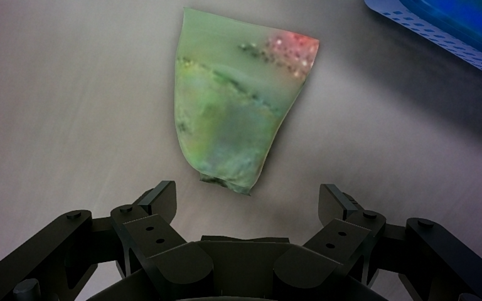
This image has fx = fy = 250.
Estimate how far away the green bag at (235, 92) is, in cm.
19.5
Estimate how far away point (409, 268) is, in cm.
9.5
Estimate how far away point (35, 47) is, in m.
0.195
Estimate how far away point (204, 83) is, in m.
0.178
